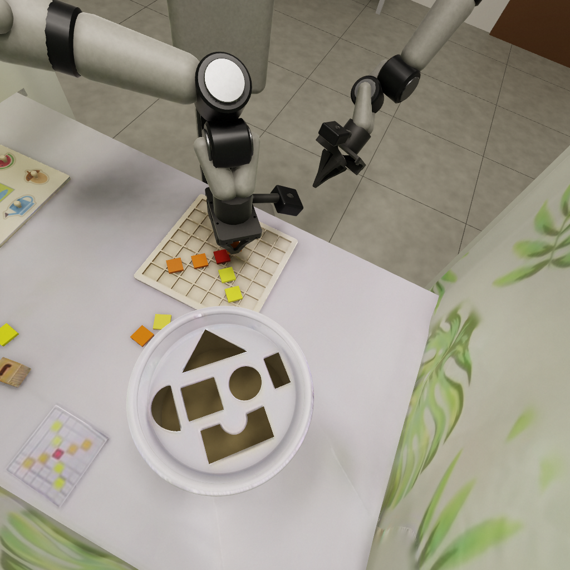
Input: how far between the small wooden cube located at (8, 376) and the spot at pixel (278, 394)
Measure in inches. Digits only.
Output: 15.6
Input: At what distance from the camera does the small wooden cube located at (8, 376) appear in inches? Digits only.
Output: 18.6
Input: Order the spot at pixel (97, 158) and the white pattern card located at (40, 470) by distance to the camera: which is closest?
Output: white pattern card located at (40, 470)
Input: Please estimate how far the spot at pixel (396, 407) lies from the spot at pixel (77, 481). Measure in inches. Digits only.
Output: 18.7
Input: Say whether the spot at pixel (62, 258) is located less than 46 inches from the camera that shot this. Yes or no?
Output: Yes.
